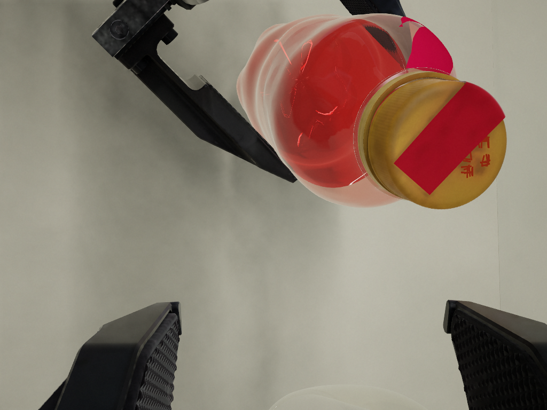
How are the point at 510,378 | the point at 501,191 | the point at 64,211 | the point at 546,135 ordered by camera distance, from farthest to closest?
1. the point at 546,135
2. the point at 501,191
3. the point at 64,211
4. the point at 510,378

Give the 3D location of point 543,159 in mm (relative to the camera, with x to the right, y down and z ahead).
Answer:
(169, -28, 392)

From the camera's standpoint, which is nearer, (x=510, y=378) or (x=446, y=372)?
(x=510, y=378)

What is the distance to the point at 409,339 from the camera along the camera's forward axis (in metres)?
0.328

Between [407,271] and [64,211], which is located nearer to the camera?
[64,211]

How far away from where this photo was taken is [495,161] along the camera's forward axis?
0.462 ft

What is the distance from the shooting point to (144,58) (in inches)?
8.06

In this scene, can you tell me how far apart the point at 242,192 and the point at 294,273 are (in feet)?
0.154

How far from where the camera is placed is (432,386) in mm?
329

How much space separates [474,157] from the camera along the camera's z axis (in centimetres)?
14.0

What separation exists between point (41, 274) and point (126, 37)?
0.114 m

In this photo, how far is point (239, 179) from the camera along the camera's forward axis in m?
0.302

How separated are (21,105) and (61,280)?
0.249 feet

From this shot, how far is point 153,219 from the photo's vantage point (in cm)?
28.1

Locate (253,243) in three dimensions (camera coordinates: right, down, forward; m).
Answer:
(-0.010, 0.019, 0.300)

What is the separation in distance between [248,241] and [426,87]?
6.88 inches

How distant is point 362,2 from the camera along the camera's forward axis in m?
0.218
